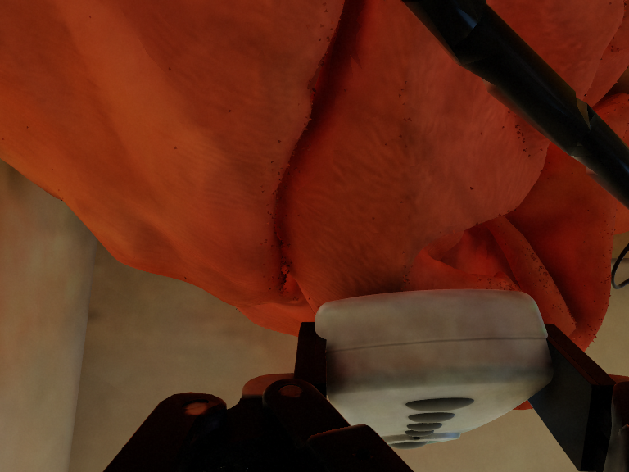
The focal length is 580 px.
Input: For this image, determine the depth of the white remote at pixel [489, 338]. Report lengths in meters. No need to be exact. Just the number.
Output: 0.14
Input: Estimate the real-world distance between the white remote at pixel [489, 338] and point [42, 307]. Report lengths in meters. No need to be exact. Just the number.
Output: 0.35
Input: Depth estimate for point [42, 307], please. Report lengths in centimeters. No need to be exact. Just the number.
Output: 40
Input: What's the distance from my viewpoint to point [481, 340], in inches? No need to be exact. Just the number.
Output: 6
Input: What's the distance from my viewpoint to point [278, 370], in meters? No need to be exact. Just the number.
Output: 0.48
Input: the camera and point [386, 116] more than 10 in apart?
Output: No
